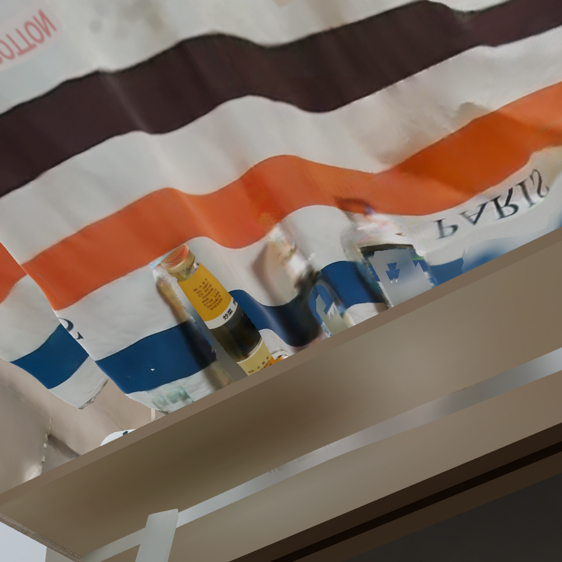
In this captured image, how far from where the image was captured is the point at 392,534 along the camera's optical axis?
3.084 feet

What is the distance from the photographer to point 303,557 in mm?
940

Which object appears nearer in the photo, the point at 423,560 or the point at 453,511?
the point at 453,511

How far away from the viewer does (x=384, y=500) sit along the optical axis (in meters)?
0.899

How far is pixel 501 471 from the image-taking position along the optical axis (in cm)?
88.7

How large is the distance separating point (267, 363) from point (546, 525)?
732mm

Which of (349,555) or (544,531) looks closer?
(349,555)

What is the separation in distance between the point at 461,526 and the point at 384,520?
431 millimetres

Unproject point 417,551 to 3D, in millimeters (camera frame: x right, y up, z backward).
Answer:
(263, -522, -1282)

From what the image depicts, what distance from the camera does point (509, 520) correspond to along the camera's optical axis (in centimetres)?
123.8

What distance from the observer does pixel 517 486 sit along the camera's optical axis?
2.983 feet

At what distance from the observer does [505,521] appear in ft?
4.073

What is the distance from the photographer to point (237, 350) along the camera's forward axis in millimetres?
764

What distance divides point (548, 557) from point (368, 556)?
340 millimetres

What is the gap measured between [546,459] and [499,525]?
434mm

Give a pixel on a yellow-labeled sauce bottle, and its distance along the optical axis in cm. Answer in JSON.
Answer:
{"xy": [233, 324], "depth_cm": 74.6}

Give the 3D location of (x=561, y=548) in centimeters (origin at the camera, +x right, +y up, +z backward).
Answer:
(49.3, -47.2, -116.8)
